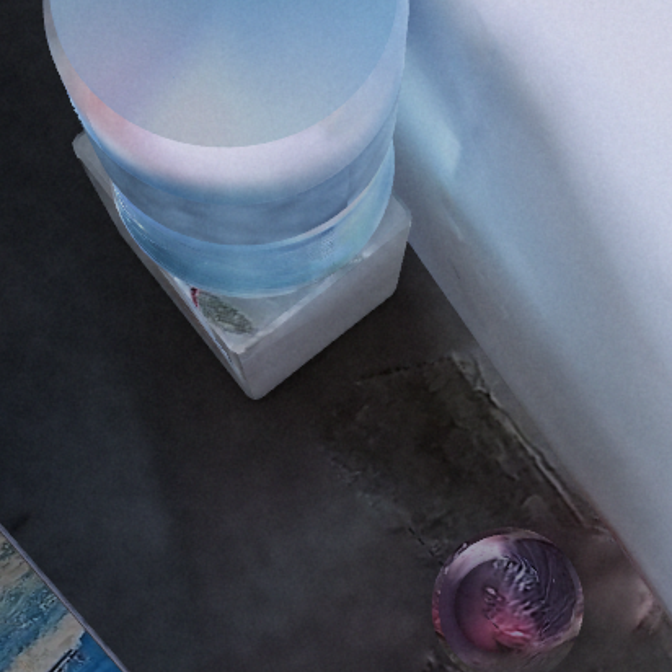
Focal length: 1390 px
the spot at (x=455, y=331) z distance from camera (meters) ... 1.76
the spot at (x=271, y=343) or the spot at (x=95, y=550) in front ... spot at (x=271, y=343)
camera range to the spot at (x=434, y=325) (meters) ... 1.77
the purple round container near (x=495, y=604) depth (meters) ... 1.69
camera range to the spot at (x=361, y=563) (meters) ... 1.71
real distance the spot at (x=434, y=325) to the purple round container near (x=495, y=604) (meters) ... 0.36
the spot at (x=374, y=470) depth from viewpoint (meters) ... 1.73
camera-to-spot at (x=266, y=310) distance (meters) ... 1.42
